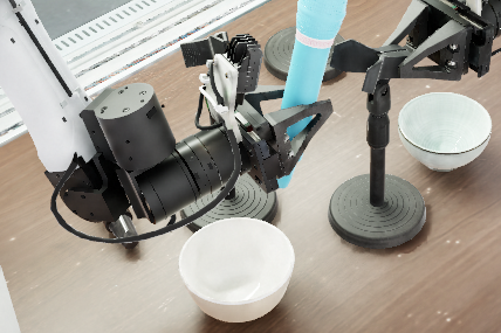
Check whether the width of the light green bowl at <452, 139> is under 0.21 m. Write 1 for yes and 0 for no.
1
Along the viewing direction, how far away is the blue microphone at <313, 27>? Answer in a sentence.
Its depth is about 1.04 m.
